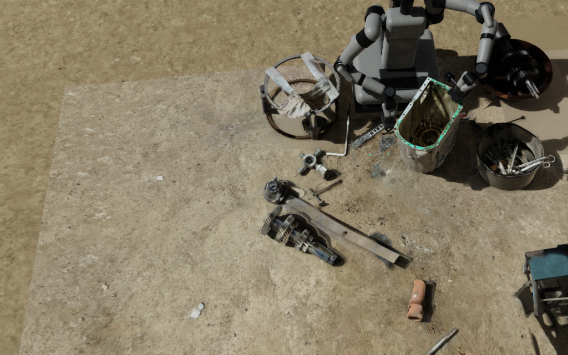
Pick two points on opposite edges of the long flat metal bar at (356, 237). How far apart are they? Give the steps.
Real size: about 67.3 cm
Edge pixels: (284, 198), (396, 260)
Apparent size = sqrt((396 - 284)^2 + (260 - 198)^2) = 128 px
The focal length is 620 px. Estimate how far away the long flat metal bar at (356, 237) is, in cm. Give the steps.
Depth = focal length * real size / apparent size = 620 * 67.3 / 128 = 326.0 cm
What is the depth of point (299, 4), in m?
3.990
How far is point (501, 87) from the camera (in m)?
3.541
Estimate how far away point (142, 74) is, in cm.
384.5
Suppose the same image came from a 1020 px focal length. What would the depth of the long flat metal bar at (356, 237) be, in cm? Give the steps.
Depth = focal length * real size / apparent size = 1020 * 67.3 / 128 = 536.3 cm
